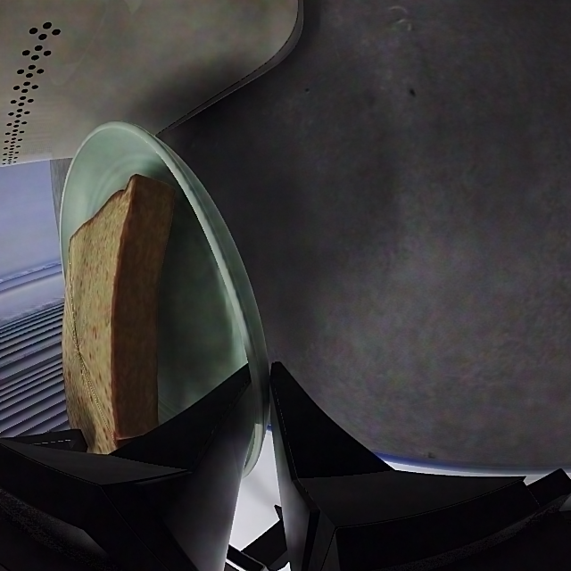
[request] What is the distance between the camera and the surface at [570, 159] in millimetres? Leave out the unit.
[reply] 82
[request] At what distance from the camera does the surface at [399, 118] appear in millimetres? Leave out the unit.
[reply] 129
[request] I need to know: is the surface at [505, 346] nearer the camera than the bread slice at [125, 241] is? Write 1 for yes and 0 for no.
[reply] 0
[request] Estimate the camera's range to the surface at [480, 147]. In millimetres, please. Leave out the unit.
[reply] 110
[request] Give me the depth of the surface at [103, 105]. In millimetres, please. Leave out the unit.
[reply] 123
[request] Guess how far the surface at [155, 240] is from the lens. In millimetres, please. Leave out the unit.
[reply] 94
